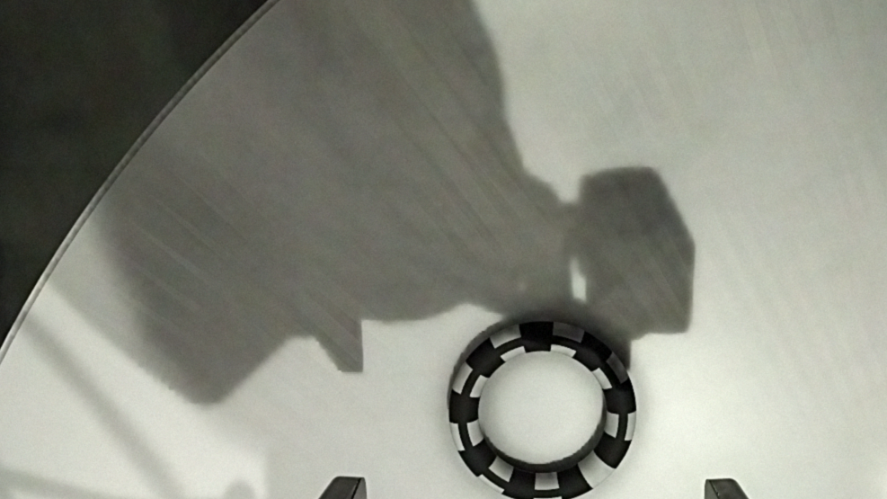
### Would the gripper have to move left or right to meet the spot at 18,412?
My answer: left.

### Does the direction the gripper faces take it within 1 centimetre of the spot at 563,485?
no

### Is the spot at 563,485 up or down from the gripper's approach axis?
Move the gripper down.

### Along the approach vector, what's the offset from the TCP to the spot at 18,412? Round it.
7 centimetres ahead.

